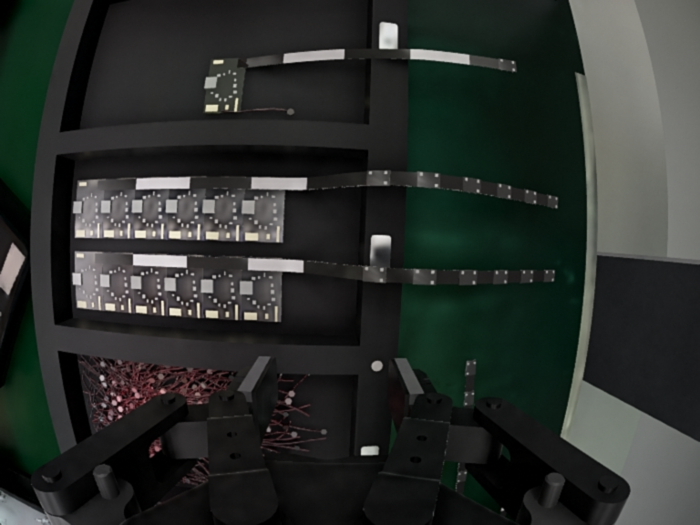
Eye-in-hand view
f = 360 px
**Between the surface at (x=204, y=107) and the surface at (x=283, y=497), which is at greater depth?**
the surface at (x=204, y=107)

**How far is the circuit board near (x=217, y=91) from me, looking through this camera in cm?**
18.3 cm

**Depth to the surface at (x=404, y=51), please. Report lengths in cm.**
17.0 cm

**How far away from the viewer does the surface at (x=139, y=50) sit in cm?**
17.6 cm

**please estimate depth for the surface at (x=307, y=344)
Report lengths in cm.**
18.1 cm

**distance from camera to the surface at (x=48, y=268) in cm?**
16.1 cm

